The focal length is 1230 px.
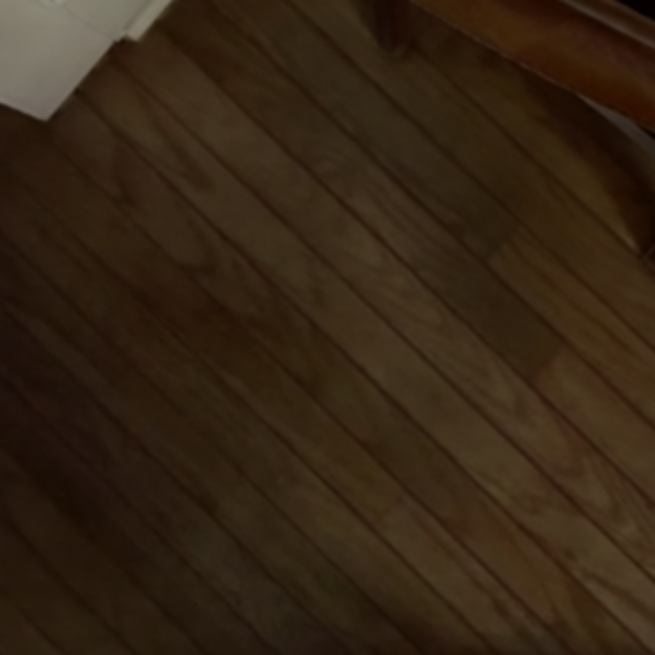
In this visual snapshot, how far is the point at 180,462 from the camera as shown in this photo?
1.345 meters

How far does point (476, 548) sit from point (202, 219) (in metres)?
0.458

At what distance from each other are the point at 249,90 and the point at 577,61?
1018mm

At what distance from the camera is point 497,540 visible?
4.181 feet

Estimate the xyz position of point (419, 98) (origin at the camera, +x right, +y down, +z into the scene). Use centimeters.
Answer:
(9.7, -23.9, 129.7)

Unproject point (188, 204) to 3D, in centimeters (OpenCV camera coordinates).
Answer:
(-14.8, -13.2, 134.7)

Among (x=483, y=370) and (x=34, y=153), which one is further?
(x=34, y=153)

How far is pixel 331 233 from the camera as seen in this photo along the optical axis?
131.4 centimetres

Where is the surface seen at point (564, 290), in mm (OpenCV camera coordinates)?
(246, -39, 1264)

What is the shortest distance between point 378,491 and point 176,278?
0.317 meters

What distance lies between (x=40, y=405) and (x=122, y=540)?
0.174 metres

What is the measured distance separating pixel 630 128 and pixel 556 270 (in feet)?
1.300

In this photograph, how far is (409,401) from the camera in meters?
1.295

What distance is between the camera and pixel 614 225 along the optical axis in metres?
1.254

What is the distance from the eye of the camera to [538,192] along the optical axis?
127.0 cm

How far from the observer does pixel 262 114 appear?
133.1cm

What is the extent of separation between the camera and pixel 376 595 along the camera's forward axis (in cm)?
130.0

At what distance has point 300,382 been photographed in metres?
1.319

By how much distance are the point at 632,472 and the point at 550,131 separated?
14.27 inches
